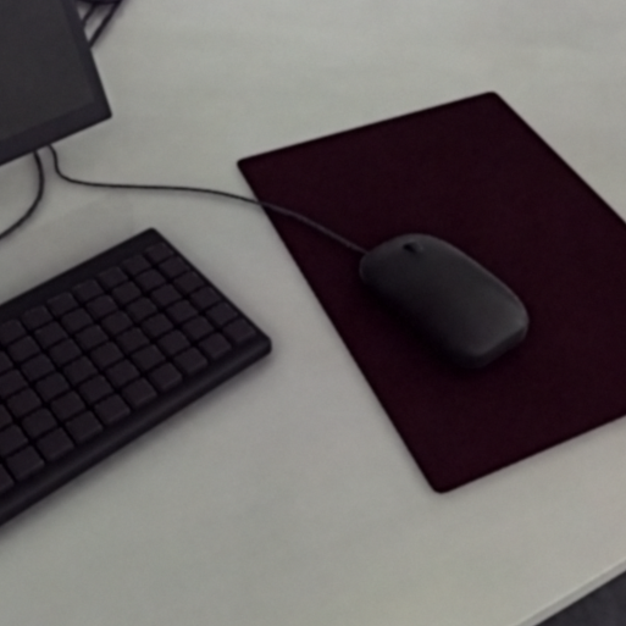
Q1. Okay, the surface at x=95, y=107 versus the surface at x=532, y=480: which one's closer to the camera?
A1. The surface at x=532, y=480

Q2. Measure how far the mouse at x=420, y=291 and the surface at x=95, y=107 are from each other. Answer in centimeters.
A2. About 30.4cm

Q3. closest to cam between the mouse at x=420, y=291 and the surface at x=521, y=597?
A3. The surface at x=521, y=597

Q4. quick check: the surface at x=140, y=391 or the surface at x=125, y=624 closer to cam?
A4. The surface at x=125, y=624

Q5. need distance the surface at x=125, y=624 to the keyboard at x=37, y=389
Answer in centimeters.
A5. About 16.1cm

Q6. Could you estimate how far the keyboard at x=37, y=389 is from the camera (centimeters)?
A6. About 54.2cm

